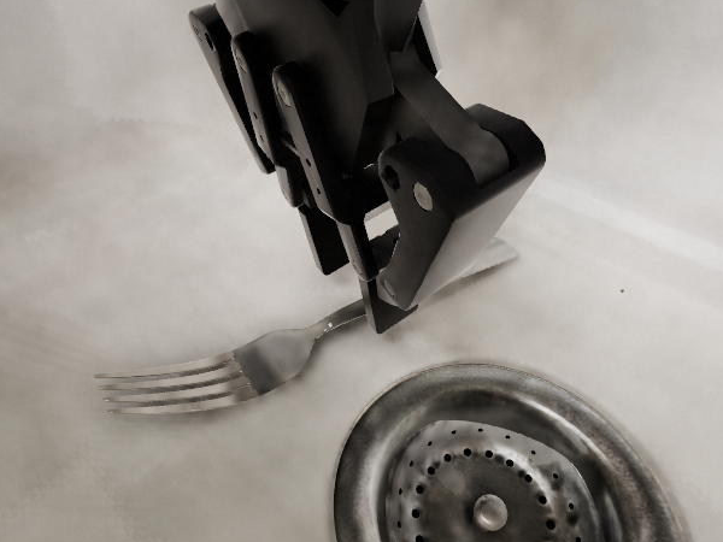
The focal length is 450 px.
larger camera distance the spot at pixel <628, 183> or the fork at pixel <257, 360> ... spot at pixel <628, 183>
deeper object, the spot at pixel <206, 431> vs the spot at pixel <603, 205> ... spot at pixel <603, 205>
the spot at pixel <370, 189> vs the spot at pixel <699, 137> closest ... spot at pixel <370, 189>
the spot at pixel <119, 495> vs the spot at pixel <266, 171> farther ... spot at pixel <266, 171>
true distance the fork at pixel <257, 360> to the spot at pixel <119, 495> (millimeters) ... 62
